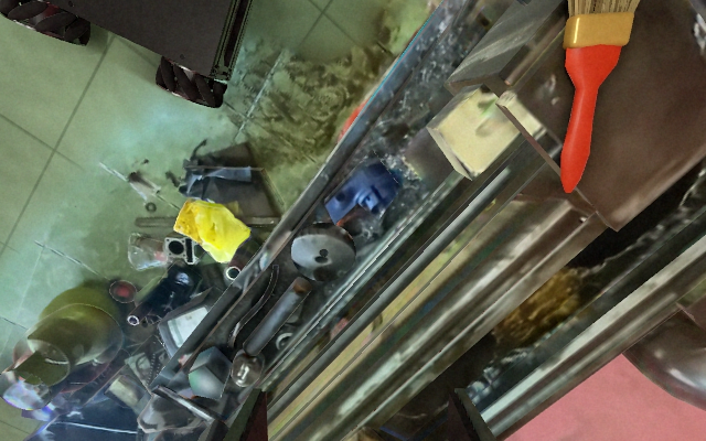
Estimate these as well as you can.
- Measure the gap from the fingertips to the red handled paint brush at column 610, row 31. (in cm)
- 26.4 cm
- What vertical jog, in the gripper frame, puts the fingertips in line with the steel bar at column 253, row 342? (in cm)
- down by 16.0 cm
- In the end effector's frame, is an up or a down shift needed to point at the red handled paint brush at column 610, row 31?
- up
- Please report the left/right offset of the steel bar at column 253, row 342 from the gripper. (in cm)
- left by 16.6 cm
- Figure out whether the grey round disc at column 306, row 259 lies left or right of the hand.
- left
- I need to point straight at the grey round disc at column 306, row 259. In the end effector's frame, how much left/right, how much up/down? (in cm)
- left by 7.6 cm, down by 2.0 cm
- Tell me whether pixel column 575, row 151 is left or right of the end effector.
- right
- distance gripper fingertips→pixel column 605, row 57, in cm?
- 25.5 cm
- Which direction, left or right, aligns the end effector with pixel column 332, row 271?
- left
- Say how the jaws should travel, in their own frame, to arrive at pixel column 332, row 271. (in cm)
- left by 3.5 cm, down by 4.1 cm, forward by 37.1 cm
